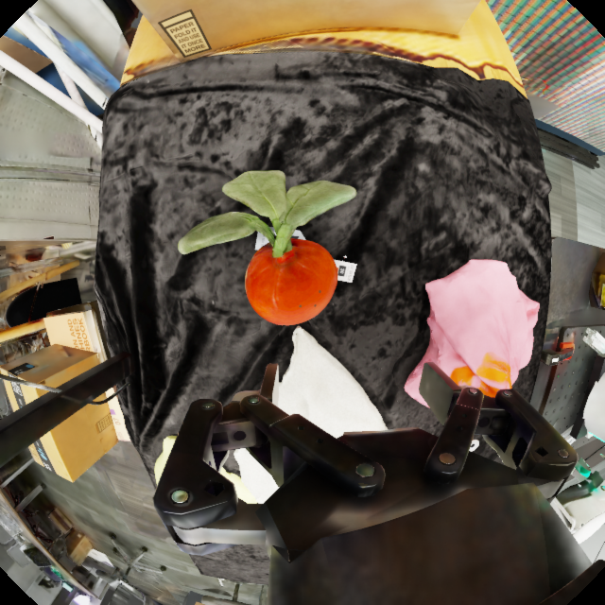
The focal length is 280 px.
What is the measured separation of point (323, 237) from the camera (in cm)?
27.2

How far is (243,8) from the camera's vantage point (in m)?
0.17

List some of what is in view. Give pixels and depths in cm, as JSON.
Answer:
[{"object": "vegetable plushy", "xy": [297, 296], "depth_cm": 21.6}, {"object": "long white tube", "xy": [69, 102], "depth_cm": 42.9}]

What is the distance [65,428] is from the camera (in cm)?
48.6

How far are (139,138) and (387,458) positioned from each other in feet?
1.26

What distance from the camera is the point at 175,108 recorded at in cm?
25.1

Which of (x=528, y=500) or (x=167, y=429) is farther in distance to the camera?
(x=167, y=429)

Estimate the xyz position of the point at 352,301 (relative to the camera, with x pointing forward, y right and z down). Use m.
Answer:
(0.281, 0.051, -0.001)

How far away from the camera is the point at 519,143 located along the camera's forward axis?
23.8 centimetres

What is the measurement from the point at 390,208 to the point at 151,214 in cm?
26.3

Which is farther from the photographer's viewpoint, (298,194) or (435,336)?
(435,336)

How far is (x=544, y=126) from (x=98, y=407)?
2282 mm

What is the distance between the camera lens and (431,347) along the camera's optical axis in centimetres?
27.2

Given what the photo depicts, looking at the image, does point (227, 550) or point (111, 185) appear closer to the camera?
point (111, 185)

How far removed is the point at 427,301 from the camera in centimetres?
27.9

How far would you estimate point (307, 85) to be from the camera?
234 mm

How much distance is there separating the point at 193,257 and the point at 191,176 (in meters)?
0.09

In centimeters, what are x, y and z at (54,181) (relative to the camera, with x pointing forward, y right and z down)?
(47.3, -65.9, -32.3)
